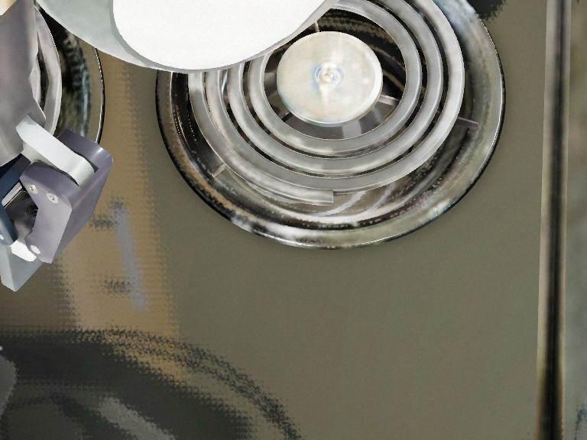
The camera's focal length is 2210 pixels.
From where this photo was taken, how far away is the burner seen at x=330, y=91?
Roughly 117.4 cm.
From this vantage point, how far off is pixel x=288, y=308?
Roughly 113.9 cm.
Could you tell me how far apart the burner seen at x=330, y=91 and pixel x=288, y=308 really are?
Roughly 12.2 cm.
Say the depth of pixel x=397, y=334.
Roughly 113.1 cm.
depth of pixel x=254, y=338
Roughly 113.3 cm.
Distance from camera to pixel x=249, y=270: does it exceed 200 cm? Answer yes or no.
No.
